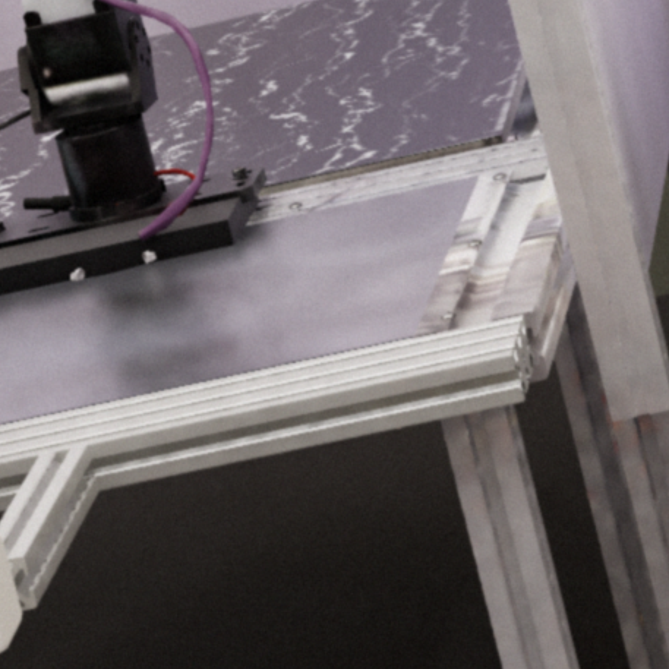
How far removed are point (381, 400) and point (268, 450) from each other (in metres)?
0.072

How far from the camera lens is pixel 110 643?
5362 millimetres

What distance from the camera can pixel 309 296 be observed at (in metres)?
3.232

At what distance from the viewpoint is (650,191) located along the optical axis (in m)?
3.709

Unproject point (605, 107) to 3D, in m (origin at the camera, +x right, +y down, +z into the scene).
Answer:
(0.168, -0.141, 3.189)

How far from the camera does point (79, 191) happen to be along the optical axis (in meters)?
3.523

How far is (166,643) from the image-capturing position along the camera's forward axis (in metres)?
5.313

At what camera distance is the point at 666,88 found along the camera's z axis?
4.009 m

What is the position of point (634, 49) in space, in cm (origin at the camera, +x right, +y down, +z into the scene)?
(22.3, -21.2, 381.5)

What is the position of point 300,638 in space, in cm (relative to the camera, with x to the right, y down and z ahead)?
(-3.4, 30.8, 521.1)

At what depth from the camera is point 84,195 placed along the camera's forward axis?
3.522 metres

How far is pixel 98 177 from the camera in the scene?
3513 millimetres

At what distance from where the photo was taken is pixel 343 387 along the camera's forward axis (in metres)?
2.978

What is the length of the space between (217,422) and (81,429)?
96mm
